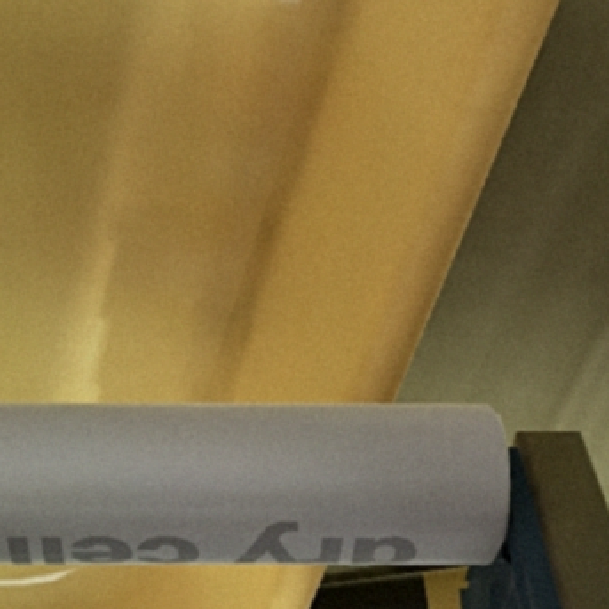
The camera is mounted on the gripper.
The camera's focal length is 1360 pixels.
**whether the spot at pixel (x=524, y=602) is farther from the viewer than the spot at pixel (x=87, y=103)
Write 1 for yes and 0 for no.**
0

**whether the spot at pixel (x=253, y=265) is farther from the viewer than the spot at pixel (x=79, y=538)
Write 1 for yes and 0 for no.**
1

**whether the spot at pixel (x=427, y=398) is farther from the viewer than the white battery at pixel (x=343, y=501)
Write 1 for yes and 0 for no.**
1

**whether the spot at pixel (x=448, y=599) is farther from the viewer than the spot at pixel (x=567, y=567)
Write 1 for yes and 0 for no.**
1

